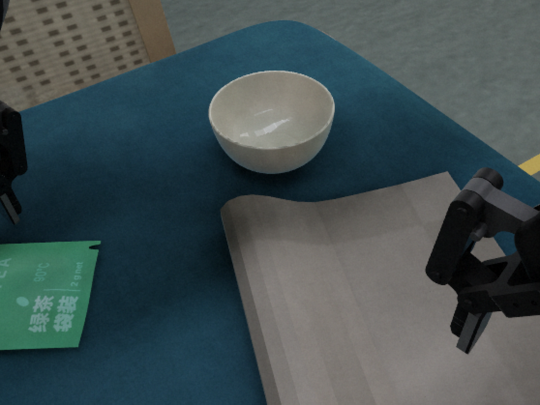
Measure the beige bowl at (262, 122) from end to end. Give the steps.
Real size ≈ 11.3 cm
Edges: (210, 122), (331, 122)
Apparent size = 331 - 210 = 121 px
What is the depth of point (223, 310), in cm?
42.9
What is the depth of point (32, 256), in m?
0.466
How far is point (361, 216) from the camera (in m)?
0.483
